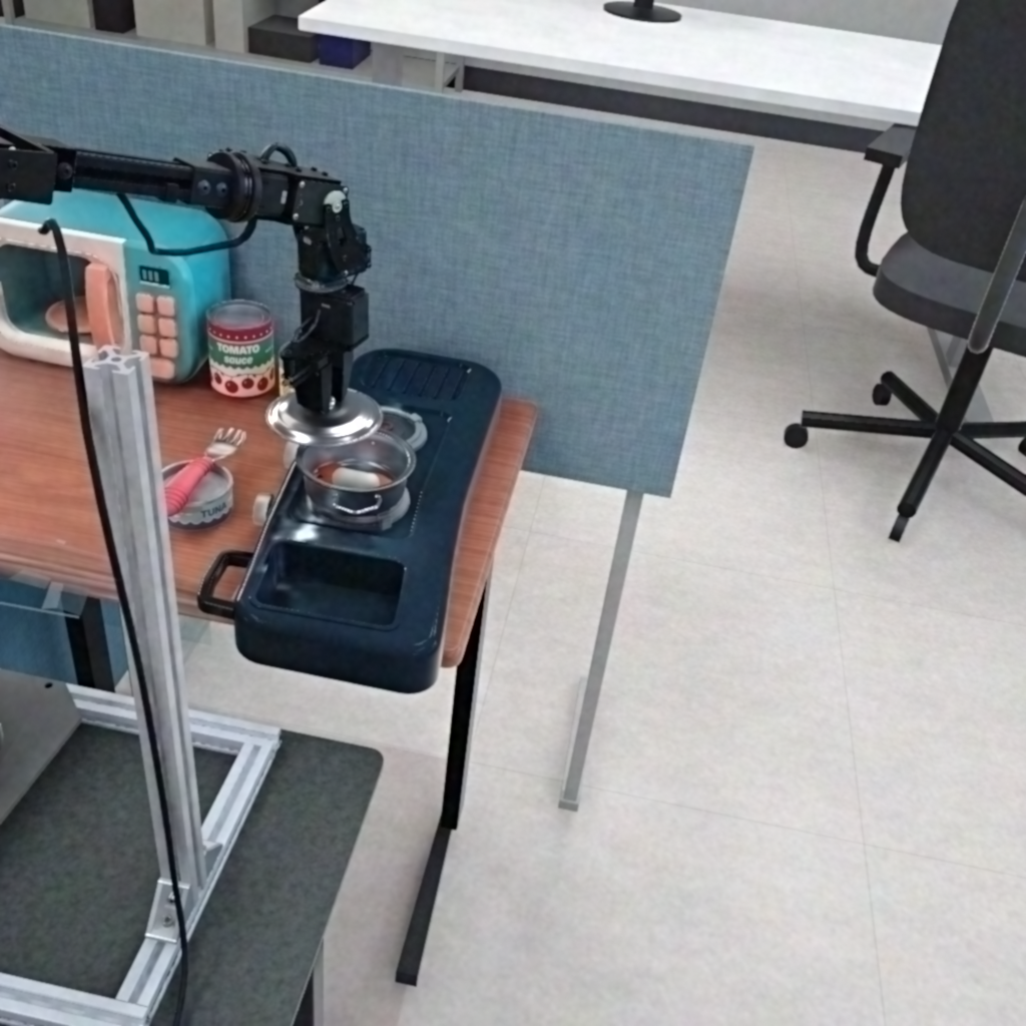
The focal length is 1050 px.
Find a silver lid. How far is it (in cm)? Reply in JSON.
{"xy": [354, 416], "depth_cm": 85.3}
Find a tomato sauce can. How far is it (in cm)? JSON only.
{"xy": [230, 354], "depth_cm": 105.4}
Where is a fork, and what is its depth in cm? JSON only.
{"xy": [182, 483], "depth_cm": 88.4}
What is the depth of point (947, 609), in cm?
202.8
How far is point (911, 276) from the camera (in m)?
2.099
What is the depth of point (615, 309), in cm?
108.1
